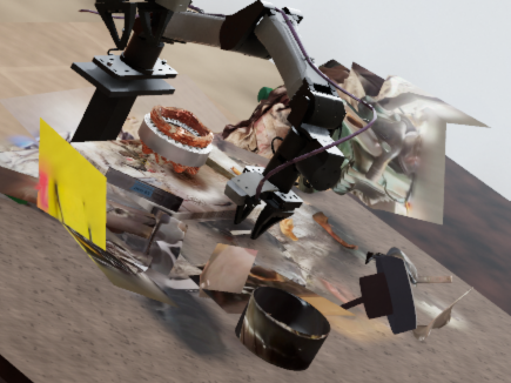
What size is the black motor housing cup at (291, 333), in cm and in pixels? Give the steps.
Actual size ~ 13.4 cm
Opposite edges: (244, 310), (320, 348)
Size in the image = sqrt((320 - 244)**2 + (348 - 310)**2) = 85 px
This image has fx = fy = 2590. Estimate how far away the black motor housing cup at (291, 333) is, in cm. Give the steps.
Depth = focal length * actual size / size in the image = 2590 * 13.4 / 85 = 408.3 cm
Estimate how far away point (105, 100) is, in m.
4.864
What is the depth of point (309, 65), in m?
4.433
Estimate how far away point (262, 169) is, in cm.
449.3
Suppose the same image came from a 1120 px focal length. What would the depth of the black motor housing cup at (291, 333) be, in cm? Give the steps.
Depth = focal length * actual size / size in the image = 1120 * 13.4 / 85 = 176.6 cm
